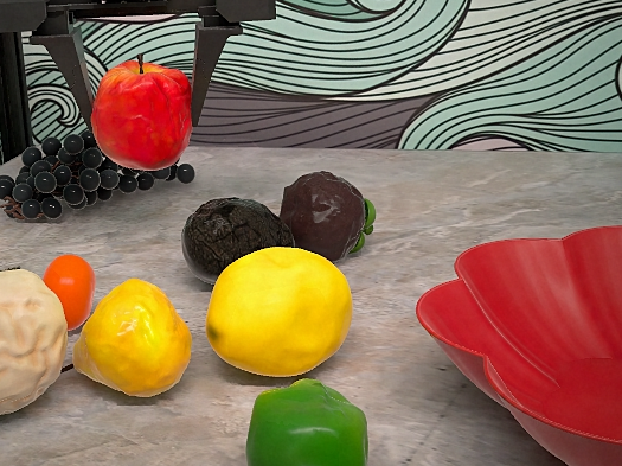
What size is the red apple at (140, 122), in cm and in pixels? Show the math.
Real size ≈ 7.4 cm
Opposite edges: (127, 167), (158, 65)
Size in pixels = √((158 − 127)² + (167 − 65)²) = 107 px
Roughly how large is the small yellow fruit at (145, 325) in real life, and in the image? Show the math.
Real size ≈ 5.3 cm
Opposite edges: (113, 388), (163, 291)
Size in pixels = √((163 − 113)² + (388 − 291)²) = 109 px
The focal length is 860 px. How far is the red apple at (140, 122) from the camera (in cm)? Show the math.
Depth = focal length × real size / size in pixels = 860 × 7.4 / 107 = 59.5 cm
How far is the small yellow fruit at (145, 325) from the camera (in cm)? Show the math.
Depth = focal length × real size / size in pixels = 860 × 5.3 / 109 = 41.8 cm
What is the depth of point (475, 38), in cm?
90.7
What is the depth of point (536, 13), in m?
0.889
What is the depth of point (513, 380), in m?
0.420
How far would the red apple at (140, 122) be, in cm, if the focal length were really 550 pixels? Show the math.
Depth = focal length × real size / size in pixels = 550 × 7.4 / 107 = 38.0 cm
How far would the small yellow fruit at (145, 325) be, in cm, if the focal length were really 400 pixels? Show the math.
Depth = focal length × real size / size in pixels = 400 × 5.3 / 109 = 19.4 cm
